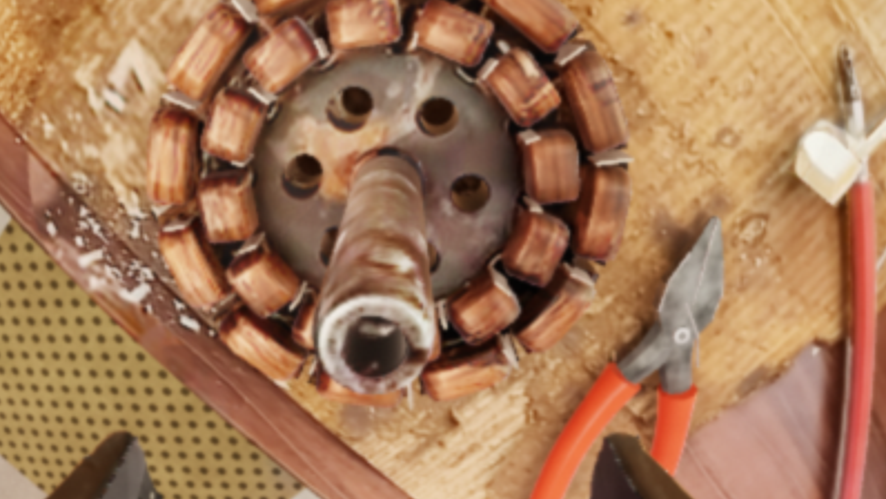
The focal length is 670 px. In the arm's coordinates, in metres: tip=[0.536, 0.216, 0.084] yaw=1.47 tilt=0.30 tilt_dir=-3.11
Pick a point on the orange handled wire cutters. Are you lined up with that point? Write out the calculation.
Orange handled wire cutters: pixel (684, 279)
Where the gripper would land: (385, 265)
Gap right in the image ≈ 0.102 m
Gap up in the image ≈ -0.017 m
Image right, in the arm's axes = (cos(yaw), sin(yaw)) = (cos(1.47), sin(1.47)) = (0.101, 0.995)
Image up, in the arm's axes = (-sin(yaw), cos(yaw)) = (-0.995, 0.101)
Move = gap right × image right + gap up × image up = 0.102 × (0.101, 0.995) + (-0.017) × (-0.995, 0.101) = (0.027, 0.100) m
New position = tip + move = (0.536, 0.216) + (0.027, 0.100) = (0.563, 0.316) m
Distance to move = √(0.027² + 0.100²) = 0.104 m
Lined up (within 0.02 m)? 0.104 ≥ 0.02, so no
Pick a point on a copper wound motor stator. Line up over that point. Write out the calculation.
Copper wound motor stator: pixel (268, 243)
Where the gripper would land: (385, 265)
Gap right in the image ≈ -0.032 m
Gap up in the image ≈ 0.006 m
Image right, in the arm's axes = (cos(yaw), sin(yaw)) = (cos(1.47), sin(1.47)) = (0.101, 0.995)
Image up, in the arm's axes = (-sin(yaw), cos(yaw)) = (-0.995, 0.101)
Move = gap right × image right + gap up × image up = -0.032 × (0.101, 0.995) + 0.006 × (-0.995, 0.101) = (-0.009, -0.031) m
New position = tip + move = (0.536, 0.216) + (-0.009, -0.031) = (0.527, 0.185) m
Distance to move = √((-0.009)² + (-0.031)²) = 0.032 m
Already lined up (within 0.02 m)? 0.032 ≥ 0.02, so no
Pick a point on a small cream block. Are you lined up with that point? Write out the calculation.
Small cream block: pixel (840, 170)
Where the gripper would land: (385, 265)
Gap right in the image ≈ 0.159 m
Gap up in the image ≈ 0.024 m
Image right, in the arm's axes = (cos(yaw), sin(yaw)) = (cos(1.47), sin(1.47)) = (0.101, 0.995)
Image up, in the arm's axes = (-sin(yaw), cos(yaw)) = (-0.995, 0.101)
Move = gap right × image right + gap up × image up = 0.159 × (0.101, 0.995) + 0.024 × (-0.995, 0.101) = (-0.008, 0.161) m
New position = tip + move = (0.536, 0.216) + (-0.008, 0.161) = (0.528, 0.377) m
Distance to move = √((-0.008)² + 0.161²) = 0.161 m
Lined up (within 0.02 m)? 0.161 ≥ 0.02, so no
